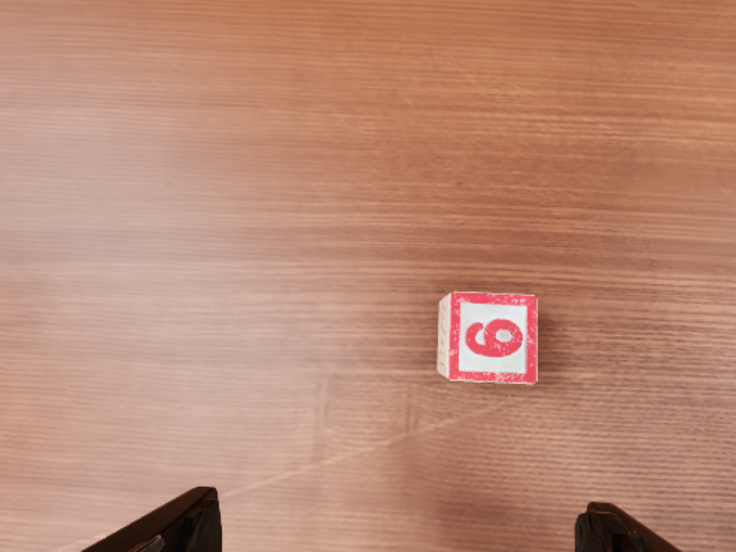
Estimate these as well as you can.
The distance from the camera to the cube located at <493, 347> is 14 centimetres.
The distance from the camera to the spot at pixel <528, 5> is 19 centimetres.
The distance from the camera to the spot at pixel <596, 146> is 18 centimetres.
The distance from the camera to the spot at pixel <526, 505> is 16 centimetres.
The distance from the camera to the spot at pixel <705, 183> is 17 centimetres.
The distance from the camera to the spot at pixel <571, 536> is 16 centimetres.
